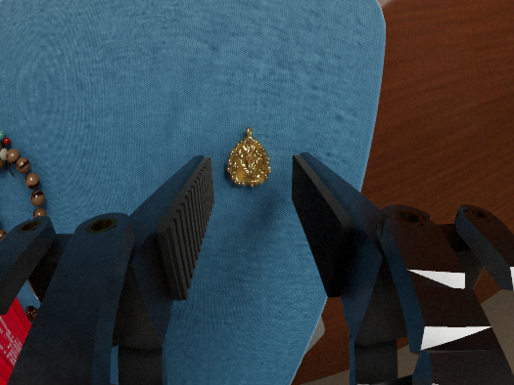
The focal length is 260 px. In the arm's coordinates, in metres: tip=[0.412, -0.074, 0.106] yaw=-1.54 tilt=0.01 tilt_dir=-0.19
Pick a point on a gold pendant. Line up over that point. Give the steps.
Gold pendant: at (246, 168)
Going straight down, the gripper lands at: (252, 170)
Gap right in the picture: about -0.003 m
Gap up in the picture: about 0.000 m
Picture right, in the arm's axes = (cos(yaw), sin(yaw)) = (cos(-1.54), sin(-1.54)) = (0.031, -1.000)
Picture up, in the arm's axes = (-sin(yaw), cos(yaw)) = (1.000, 0.031)
Move = gap right * picture right + gap up * picture up = -0.003 * (0.031, -1.000) + 0.000 * (1.000, 0.031) = (0.000, 0.003) m
Target = tip + move = (0.412, -0.074) + (0.000, 0.003) = (0.412, -0.071) m
Length of the move = sqrt(0.000^2 + 0.003^2) = 0.003 m
Lined up to begin with (within 0.02 m)? 0.003 < 0.02, so yes
